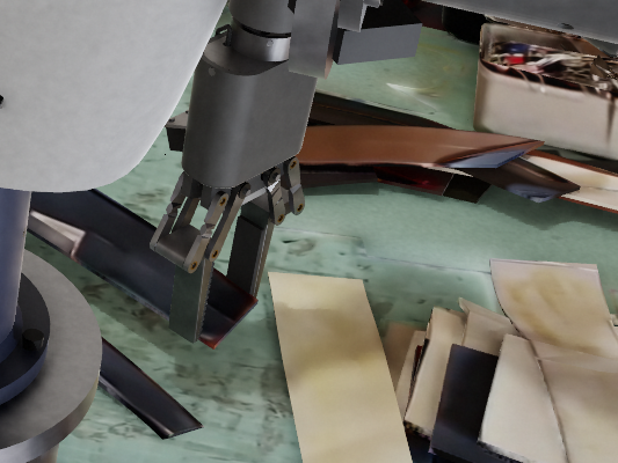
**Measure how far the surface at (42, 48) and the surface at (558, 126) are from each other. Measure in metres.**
From the surface at (42, 48) to the surface at (558, 126) it is 0.92 m.

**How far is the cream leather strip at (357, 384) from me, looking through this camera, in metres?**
The cream leather strip at (357, 384) lies at roughly 1.55 m from the camera.

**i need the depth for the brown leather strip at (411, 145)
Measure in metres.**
The brown leather strip at (411, 145) lies at roughly 1.77 m from the camera.

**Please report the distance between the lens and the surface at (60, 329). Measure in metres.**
From the lens, the surface at (60, 329) is about 1.18 m away.

